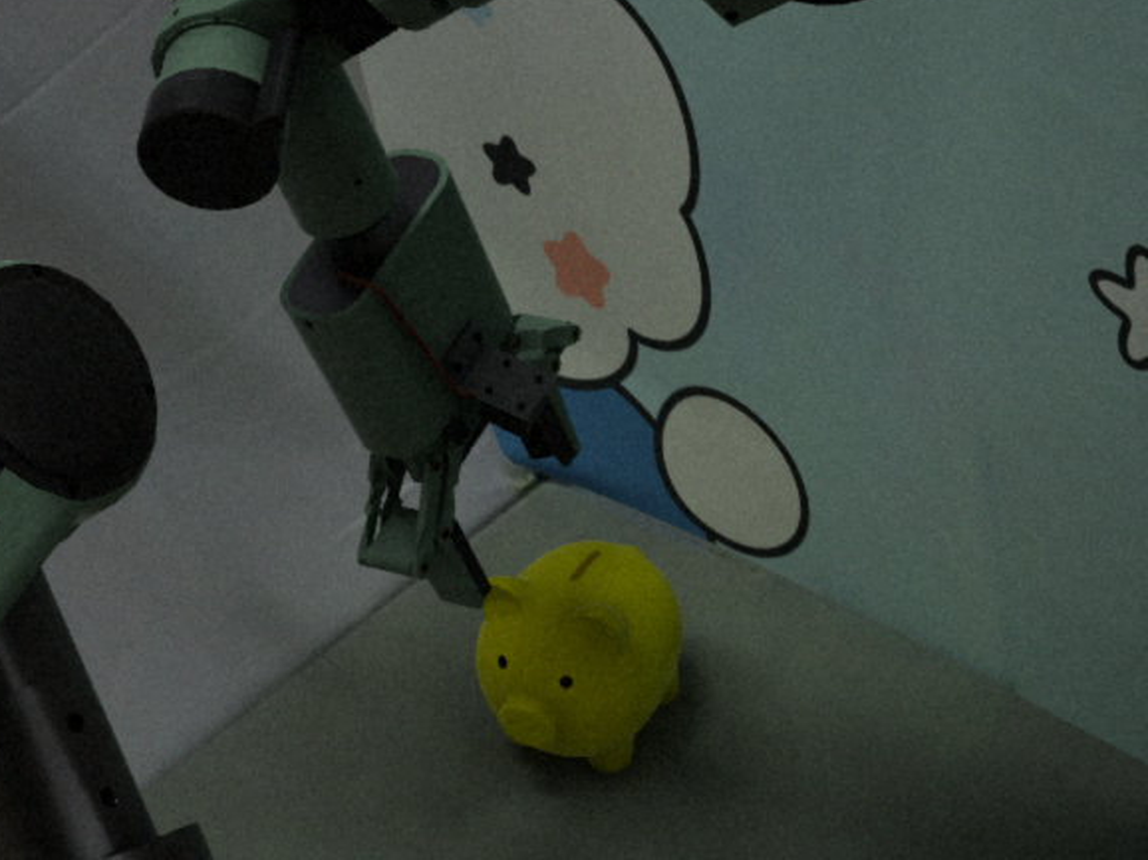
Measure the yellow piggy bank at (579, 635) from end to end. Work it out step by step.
True size: about 10.3 cm
Endpoints: (570, 756), (587, 540)
Apparent size = sqrt((587 - 570)^2 + (756 - 540)^2) = 217 px
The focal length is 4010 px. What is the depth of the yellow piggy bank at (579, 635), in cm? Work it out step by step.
Distance from the camera = focal length * true size / apparent size = 4010 * 10.3 / 217 = 190.3 cm
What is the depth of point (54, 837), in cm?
97.8
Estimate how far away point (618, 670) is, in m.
1.870
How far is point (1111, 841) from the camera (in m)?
1.857
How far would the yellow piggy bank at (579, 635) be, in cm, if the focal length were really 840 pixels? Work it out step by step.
Distance from the camera = focal length * true size / apparent size = 840 * 10.3 / 217 = 39.9 cm
